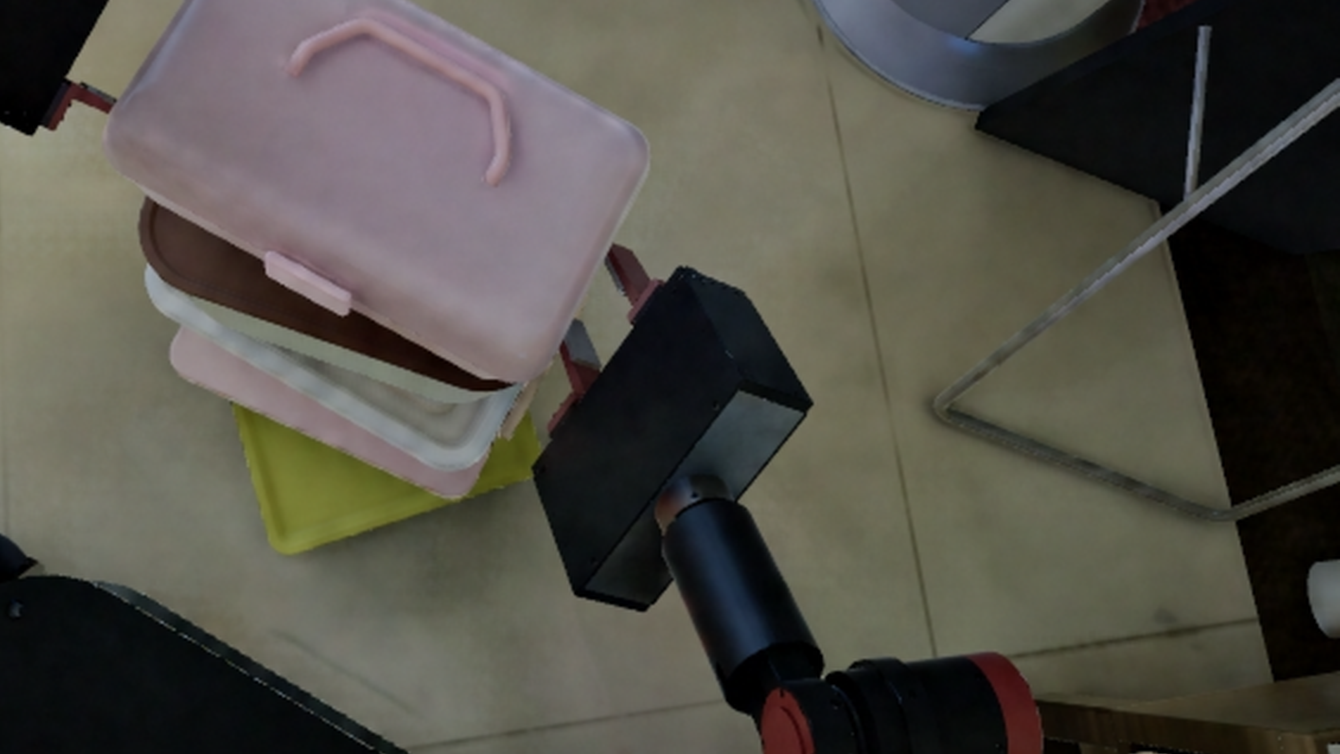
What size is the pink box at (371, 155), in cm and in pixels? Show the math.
Physical span ≈ 24.5 cm
Endpoints: (159, 38), (593, 279)
Span in pixels = sqrt((593 - 159)^2 + (279 - 38)^2) = 496 px
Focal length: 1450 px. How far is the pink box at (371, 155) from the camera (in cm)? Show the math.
Distance = focal length * physical span / span in pixels = 1450 * 24.5 / 496 = 71.6 cm
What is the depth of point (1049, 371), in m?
1.406
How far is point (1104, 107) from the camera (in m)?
1.260
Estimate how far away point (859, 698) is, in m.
0.554
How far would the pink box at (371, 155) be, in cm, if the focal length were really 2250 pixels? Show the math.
Distance = focal length * physical span / span in pixels = 2250 * 24.5 / 496 = 111.1 cm
